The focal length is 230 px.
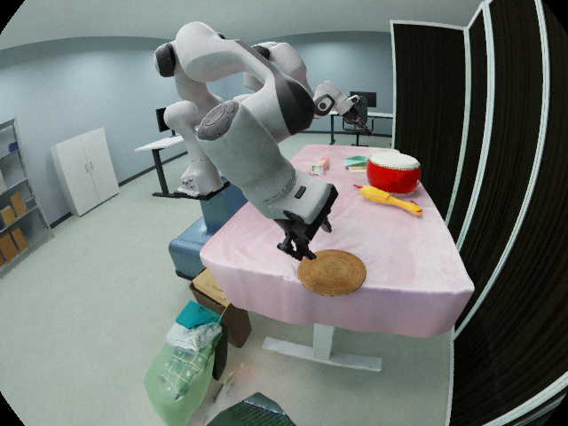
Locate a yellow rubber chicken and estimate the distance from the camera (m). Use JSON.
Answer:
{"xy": [367, 193], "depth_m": 0.780}

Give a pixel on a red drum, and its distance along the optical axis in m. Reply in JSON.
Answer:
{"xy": [381, 172], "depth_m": 0.796}

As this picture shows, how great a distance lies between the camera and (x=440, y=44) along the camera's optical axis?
1.088 meters

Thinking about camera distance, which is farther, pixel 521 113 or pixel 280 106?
pixel 521 113

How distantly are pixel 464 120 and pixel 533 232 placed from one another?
4.103 feet

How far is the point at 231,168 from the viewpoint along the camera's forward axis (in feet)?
0.922

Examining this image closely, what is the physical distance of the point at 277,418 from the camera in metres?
0.427

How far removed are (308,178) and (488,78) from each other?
4.176ft

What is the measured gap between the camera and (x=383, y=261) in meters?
0.512

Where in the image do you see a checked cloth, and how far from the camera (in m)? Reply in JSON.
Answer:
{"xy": [187, 377], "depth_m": 0.632}

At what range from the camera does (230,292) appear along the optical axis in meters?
0.588

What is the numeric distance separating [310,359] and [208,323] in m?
0.516

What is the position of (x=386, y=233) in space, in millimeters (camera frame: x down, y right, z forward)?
(59, 291, 610)

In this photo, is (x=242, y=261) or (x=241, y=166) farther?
(x=242, y=261)

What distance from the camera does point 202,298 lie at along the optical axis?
90.6cm

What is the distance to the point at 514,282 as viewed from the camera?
19.09 inches

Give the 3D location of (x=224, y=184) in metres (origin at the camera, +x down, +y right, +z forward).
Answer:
(-0.127, -0.264, 0.991)

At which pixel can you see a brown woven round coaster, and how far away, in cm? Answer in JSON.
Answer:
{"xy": [337, 274], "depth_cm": 48.4}

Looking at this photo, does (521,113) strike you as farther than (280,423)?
Yes

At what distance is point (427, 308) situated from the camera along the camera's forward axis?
0.421 meters

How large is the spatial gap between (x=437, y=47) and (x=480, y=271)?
1.527 metres
